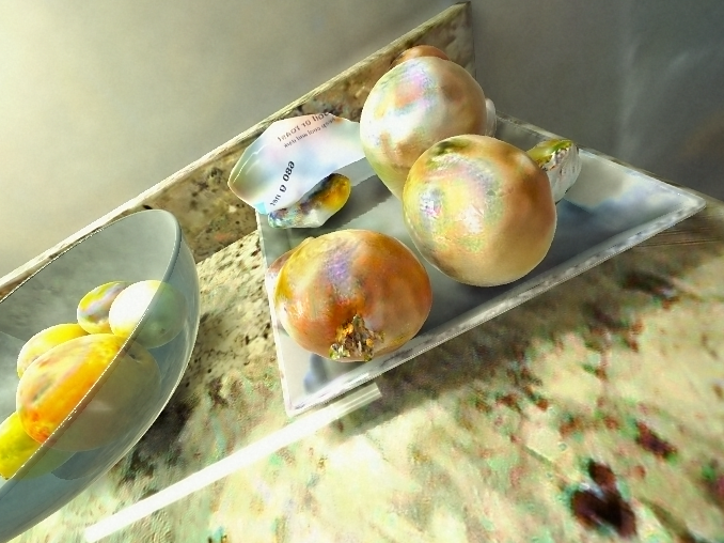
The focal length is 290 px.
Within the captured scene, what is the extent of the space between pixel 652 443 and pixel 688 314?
0.247 feet

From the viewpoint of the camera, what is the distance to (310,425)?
198mm

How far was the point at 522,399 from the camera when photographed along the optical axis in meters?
0.167

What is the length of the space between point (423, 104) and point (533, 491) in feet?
0.715

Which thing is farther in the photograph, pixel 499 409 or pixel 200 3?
pixel 200 3

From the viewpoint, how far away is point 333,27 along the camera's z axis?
30.8 centimetres

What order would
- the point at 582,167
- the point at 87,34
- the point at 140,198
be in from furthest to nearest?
1. the point at 140,198
2. the point at 87,34
3. the point at 582,167

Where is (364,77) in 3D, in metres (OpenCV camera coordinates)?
(0.001, -0.207, 0.327)

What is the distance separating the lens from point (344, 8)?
0.301m

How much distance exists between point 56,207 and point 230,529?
1.233ft

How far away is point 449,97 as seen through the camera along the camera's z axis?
0.616 feet

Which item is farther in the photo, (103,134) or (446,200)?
(103,134)

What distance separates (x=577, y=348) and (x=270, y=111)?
0.356m

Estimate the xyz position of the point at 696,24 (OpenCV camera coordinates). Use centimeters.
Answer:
(46.7, -34.4, 44.9)

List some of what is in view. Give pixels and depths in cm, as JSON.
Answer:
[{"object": "white packaging", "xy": [265, 172], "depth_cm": 26.7}, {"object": "onion", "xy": [462, 196], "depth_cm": 15.1}]

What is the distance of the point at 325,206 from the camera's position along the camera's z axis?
0.305m

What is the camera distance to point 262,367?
245mm

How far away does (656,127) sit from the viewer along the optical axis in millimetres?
554
